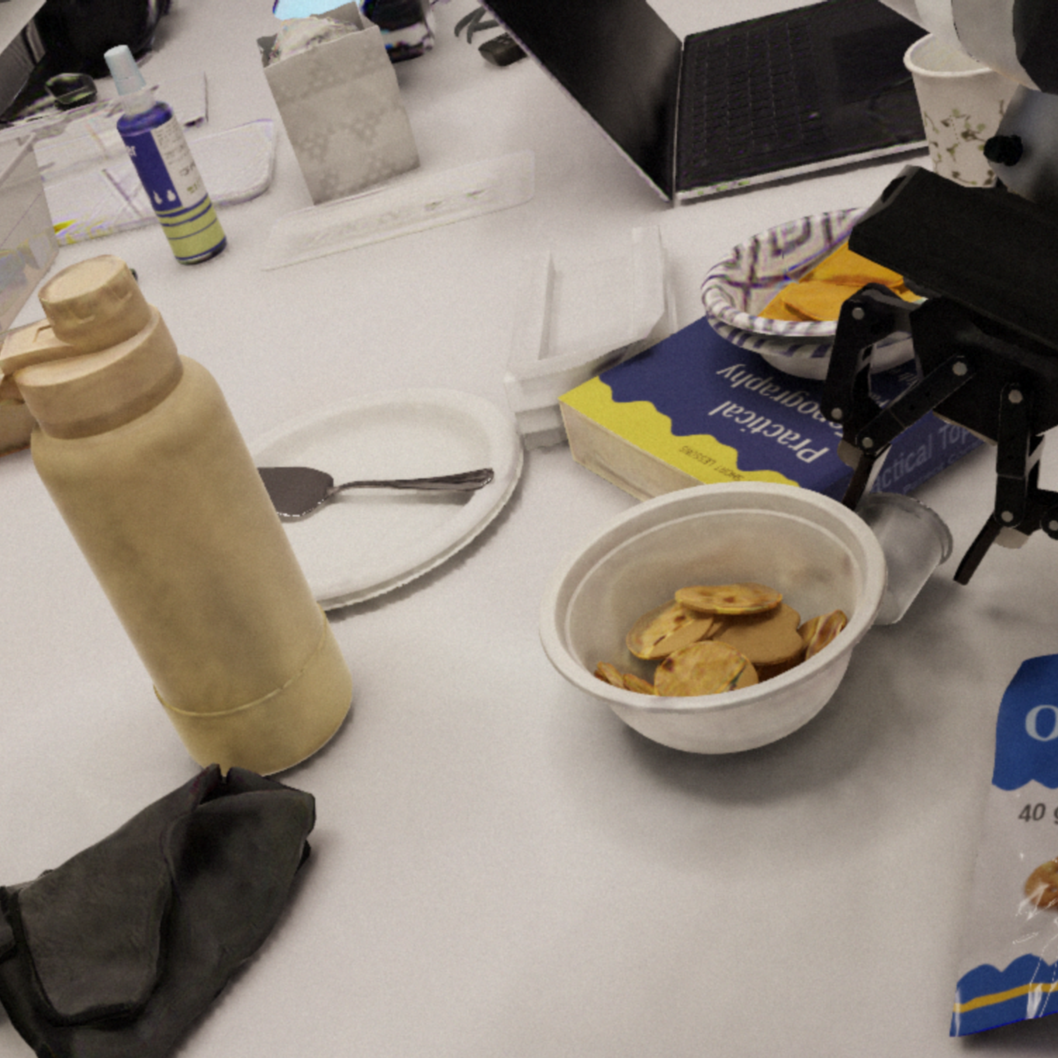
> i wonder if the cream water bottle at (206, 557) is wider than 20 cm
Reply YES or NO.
NO.
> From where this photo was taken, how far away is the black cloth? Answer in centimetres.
62.0 cm.
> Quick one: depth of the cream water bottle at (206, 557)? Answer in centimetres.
64.5 cm.
